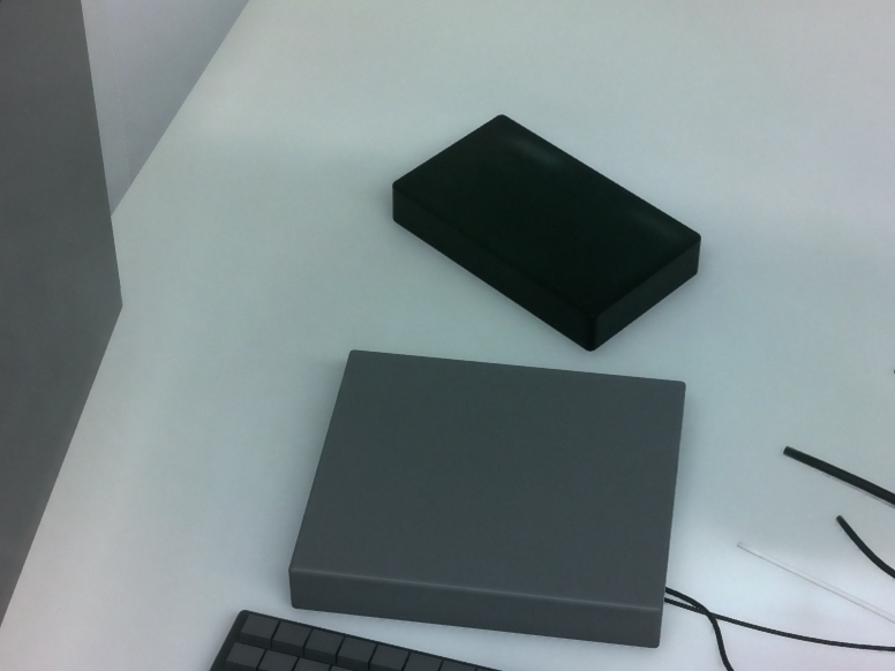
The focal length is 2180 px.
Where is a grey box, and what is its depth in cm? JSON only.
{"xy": [443, 522], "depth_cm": 124.8}
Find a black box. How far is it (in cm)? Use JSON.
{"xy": [493, 208], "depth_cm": 147.2}
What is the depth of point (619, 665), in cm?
121.2
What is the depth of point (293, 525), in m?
1.295
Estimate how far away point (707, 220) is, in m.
1.512
